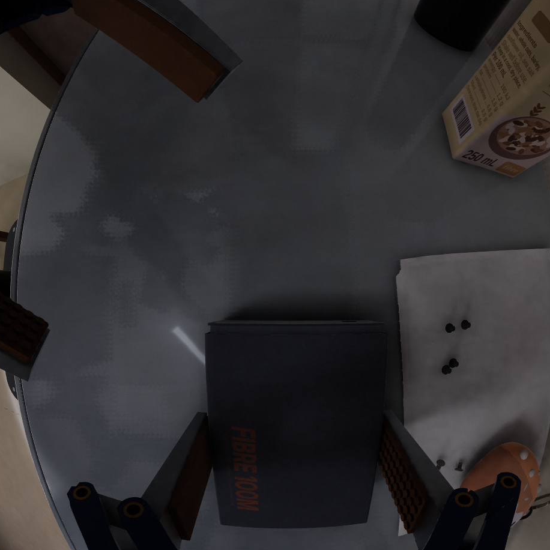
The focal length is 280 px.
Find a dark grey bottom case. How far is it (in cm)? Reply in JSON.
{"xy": [306, 327], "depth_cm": 10.2}
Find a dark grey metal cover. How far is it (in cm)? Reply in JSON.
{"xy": [320, 444], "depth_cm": 9.9}
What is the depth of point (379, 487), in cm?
12.4
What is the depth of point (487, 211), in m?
0.129
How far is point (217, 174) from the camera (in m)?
0.131
